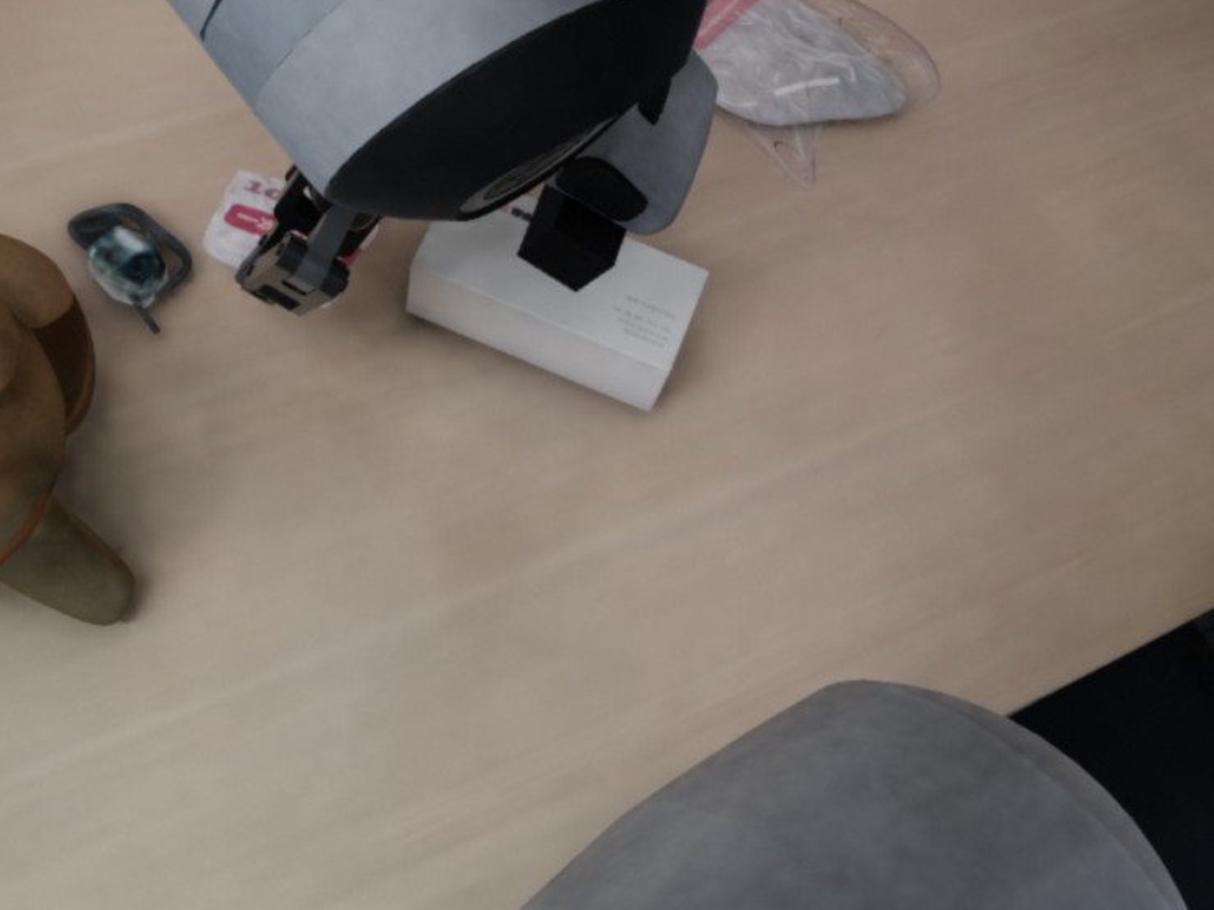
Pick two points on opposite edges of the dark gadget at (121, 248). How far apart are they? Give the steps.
Real size: about 5.7 cm
Endpoints: (80, 213), (170, 290)
Size in the image = sqrt((170 - 80)^2 + (290 - 213)^2) = 118 px
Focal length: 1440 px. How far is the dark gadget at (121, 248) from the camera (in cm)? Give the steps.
Distance from the camera = focal length * real size / size in the image = 1440 * 5.7 / 118 = 69.6 cm
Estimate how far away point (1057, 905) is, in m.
0.223
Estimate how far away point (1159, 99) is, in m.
0.835
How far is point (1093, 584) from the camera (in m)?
0.698
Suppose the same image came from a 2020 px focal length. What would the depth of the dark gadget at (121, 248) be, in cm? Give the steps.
Distance from the camera = focal length * real size / size in the image = 2020 * 5.7 / 118 = 97.6 cm
